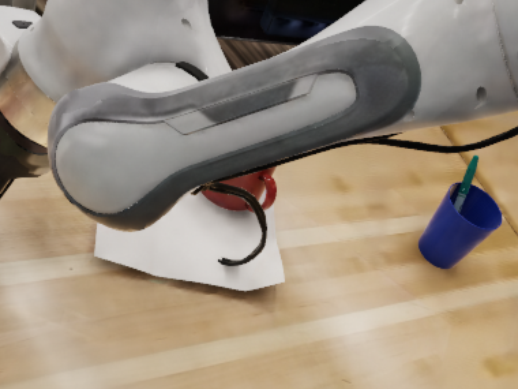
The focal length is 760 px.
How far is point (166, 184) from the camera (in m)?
0.487
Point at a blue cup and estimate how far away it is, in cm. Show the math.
Location: (445, 251)
Endpoints: (424, 257), (487, 193)
Size in the image = √((487 − 424)² + (257 − 193)²) = 90 px
Actual size ≈ 11.8 cm
Distance = focal length × actual size ÷ size in the image = 760 × 11.8 ÷ 90 = 99.6 cm
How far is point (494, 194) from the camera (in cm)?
119.4
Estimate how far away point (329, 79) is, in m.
0.445
